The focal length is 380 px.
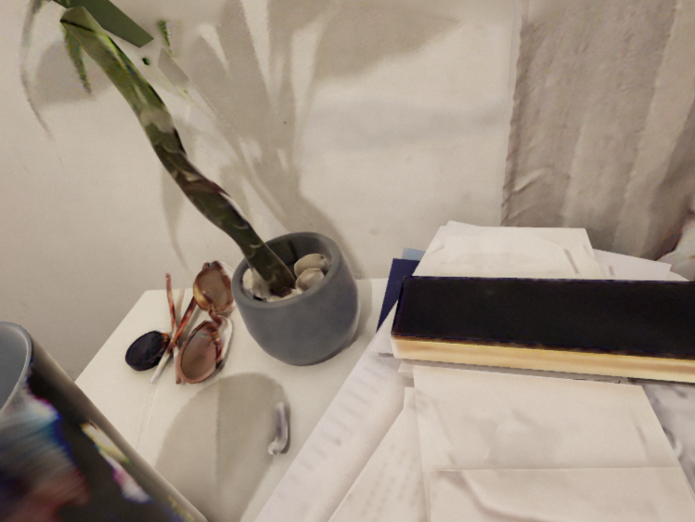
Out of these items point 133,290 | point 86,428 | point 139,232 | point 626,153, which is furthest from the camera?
point 133,290

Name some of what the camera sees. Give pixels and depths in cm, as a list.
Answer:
- board eraser [567,334]: 15.1 cm
- small bent rod [280,417]: 23.1 cm
- brown glasses [191,359]: 27.4 cm
- dark oval disc [149,351]: 29.9 cm
- grey pot [304,315]: 22.7 cm

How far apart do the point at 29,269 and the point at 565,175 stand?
53.6 cm

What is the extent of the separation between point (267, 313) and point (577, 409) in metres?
0.160

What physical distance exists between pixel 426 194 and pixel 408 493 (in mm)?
219

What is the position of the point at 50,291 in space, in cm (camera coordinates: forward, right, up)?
(45.8, -34.1, -3.5)

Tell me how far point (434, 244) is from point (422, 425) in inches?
4.85

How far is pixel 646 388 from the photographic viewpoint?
0.159 meters

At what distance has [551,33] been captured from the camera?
0.682 feet

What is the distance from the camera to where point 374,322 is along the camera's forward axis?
279 millimetres

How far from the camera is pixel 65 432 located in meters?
0.116

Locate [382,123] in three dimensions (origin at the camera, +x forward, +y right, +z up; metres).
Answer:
(0.272, 0.026, 0.099)

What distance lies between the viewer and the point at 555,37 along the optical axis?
0.679 feet

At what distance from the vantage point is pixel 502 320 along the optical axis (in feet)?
0.538

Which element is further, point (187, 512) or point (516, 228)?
point (516, 228)

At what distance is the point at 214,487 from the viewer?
0.216 metres

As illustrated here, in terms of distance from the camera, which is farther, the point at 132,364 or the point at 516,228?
the point at 132,364

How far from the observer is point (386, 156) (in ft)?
0.944
